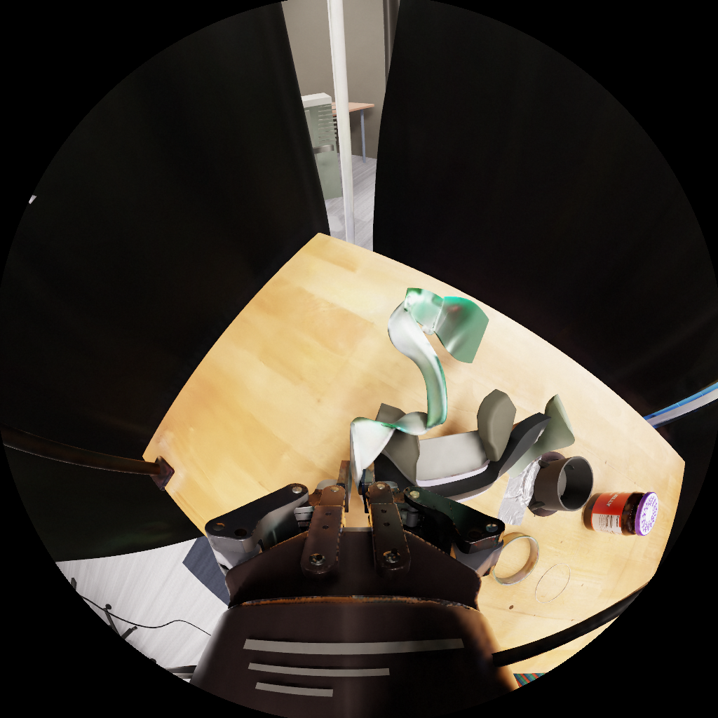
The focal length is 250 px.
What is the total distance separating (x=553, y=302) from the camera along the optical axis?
20.64 inches

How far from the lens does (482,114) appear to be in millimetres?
269

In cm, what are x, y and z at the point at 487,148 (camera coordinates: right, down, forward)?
(25.9, -42.4, 33.4)

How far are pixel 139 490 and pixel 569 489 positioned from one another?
0.85 m

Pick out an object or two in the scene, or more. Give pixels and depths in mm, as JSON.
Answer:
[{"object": "tape roll", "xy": [508, 538], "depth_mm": 246}, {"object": "dark container", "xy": [599, 506], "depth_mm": 218}]

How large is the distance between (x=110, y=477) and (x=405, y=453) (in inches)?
22.27

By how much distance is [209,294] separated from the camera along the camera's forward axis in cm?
39.5

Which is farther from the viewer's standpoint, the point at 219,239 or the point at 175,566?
the point at 175,566

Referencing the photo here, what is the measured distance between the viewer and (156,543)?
407mm

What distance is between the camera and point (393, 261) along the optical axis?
460mm

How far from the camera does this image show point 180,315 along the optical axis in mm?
354

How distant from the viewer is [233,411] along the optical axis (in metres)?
0.36

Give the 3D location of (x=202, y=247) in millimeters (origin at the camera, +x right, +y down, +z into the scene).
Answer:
(-258, -183, 332)

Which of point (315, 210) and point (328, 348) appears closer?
point (328, 348)

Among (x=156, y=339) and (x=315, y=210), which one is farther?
(x=315, y=210)

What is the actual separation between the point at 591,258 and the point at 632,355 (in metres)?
0.39

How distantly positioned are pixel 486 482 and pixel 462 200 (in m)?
0.59

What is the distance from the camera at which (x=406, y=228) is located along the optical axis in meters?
0.64
